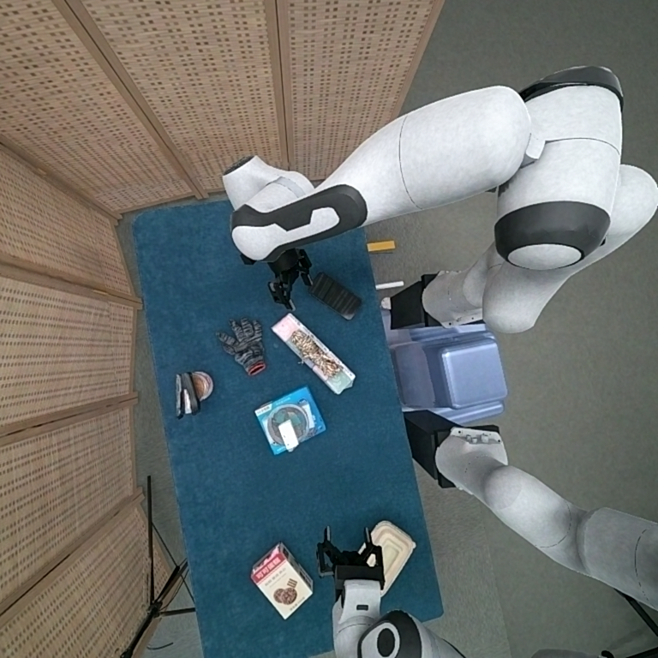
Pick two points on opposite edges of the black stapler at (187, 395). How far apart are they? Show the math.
Real size ≈ 11.1 cm
Edges: (187, 372), (188, 412)
Apparent size = √((188 - 187)² + (412 - 372)²) = 40 px
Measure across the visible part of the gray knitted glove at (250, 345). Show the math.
Real size ≈ 14.5 cm
Edges: (229, 324), (263, 358)
Apparent size = √((263 - 229)² + (358 - 324)²) = 48 px
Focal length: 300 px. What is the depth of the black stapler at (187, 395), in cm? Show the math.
Distance from the camera = focal length · real size / apparent size = 300 · 11.1 / 40 = 83.2 cm
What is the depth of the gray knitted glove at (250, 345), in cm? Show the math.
Distance from the camera = focal length · real size / apparent size = 300 · 14.5 / 48 = 90.6 cm
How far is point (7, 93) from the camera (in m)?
0.88
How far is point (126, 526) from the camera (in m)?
1.36
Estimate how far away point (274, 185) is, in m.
0.50
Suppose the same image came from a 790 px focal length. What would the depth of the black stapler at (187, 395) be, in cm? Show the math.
Distance from the camera = focal length · real size / apparent size = 790 · 11.1 / 40 = 219.2 cm
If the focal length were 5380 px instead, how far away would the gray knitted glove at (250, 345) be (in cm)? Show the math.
Distance from the camera = focal length · real size / apparent size = 5380 · 14.5 / 48 = 1625.2 cm
